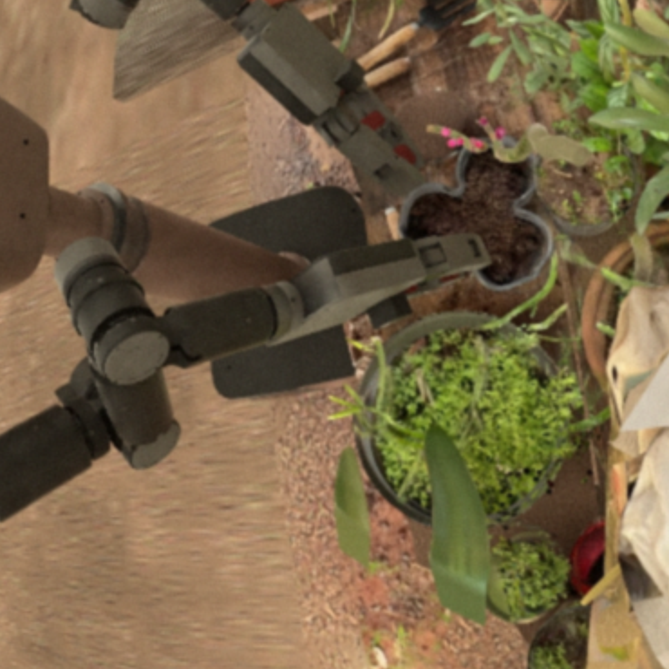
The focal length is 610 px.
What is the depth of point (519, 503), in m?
0.714
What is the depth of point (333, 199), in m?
1.452
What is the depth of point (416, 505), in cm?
75.5
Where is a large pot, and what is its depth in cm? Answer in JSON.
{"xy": [456, 376], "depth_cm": 73.8}
